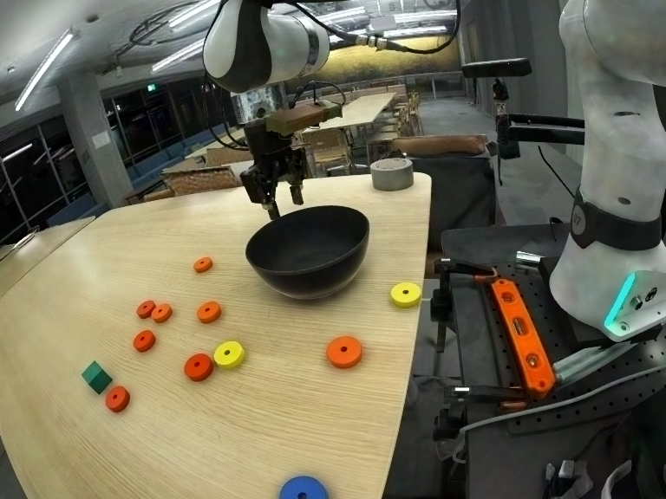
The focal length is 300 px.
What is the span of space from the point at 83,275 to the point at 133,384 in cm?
53.9

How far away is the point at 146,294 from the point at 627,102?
29.60 inches

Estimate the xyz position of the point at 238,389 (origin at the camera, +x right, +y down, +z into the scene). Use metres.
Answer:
(-0.099, 0.148, 0.282)

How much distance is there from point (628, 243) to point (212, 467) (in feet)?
1.523

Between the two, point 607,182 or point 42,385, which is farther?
point 42,385

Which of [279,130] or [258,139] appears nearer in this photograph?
[279,130]

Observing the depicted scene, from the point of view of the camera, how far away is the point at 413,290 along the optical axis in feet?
1.134

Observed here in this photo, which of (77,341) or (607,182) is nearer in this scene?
(607,182)

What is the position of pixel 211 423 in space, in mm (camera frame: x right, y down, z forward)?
(-122, 174, 248)

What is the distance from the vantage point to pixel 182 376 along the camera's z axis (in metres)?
0.305

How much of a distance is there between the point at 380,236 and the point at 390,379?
0.870ft

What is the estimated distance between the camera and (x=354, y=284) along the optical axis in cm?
39.5

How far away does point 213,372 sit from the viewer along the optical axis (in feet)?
1.000

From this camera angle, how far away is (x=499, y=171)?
33.99 inches

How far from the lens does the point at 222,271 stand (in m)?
0.489

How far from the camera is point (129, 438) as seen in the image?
230 mm

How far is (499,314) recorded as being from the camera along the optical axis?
1.187ft
